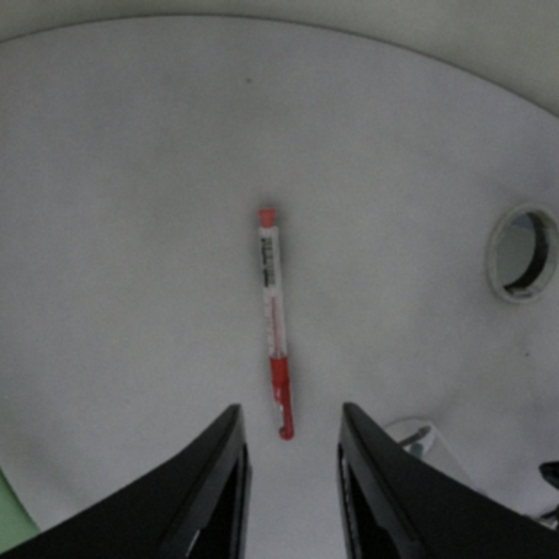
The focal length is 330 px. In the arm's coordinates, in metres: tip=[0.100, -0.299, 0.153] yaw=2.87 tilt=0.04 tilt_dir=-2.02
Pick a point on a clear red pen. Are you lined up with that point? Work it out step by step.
Clear red pen: at (267, 254)
Going straight down, the gripper lands at: (288, 305)
Gap right in the picture ≈ -0.011 m
Gap up in the picture ≈ 0.031 m
Picture right, in the arm's axes = (cos(yaw), sin(yaw)) = (cos(2.87), sin(2.87)) = (-0.963, 0.268)
Picture up, in the arm's axes = (-sin(yaw), cos(yaw)) = (-0.268, -0.963)
Move = gap right × picture right + gap up × picture up = -0.011 × (-0.963, 0.268) + 0.031 × (-0.268, -0.963) = (0.002, -0.033) m
New position = tip + move = (0.100, -0.299) + (0.002, -0.033) = (0.102, -0.332) m
Length of the move = √(0.002² + (-0.033)²) = 0.033 m
Lined up (within 0.02 m)? 0.033 ≥ 0.02, so no
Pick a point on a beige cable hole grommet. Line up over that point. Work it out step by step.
Beige cable hole grommet: at (549, 268)
Going straight down, the gripper lands at: (288, 305)
Gap right in the picture ≈ 0.179 m
Gap up in the picture ≈ 0.020 m
Picture right, in the arm's axes = (cos(yaw), sin(yaw)) = (cos(2.87), sin(2.87)) = (-0.963, 0.268)
Picture up, in the arm's axes = (-sin(yaw), cos(yaw)) = (-0.268, -0.963)
Move = gap right × picture right + gap up × picture up = 0.179 × (-0.963, 0.268) + 0.020 × (-0.268, -0.963) = (-0.178, 0.029) m
New position = tip + move = (0.100, -0.299) + (-0.178, 0.029) = (-0.078, -0.270) m
Length of the move = √((-0.178)² + 0.029²) = 0.180 m
Lined up to begin with (within 0.02 m)? 0.180 ≥ 0.02, so no
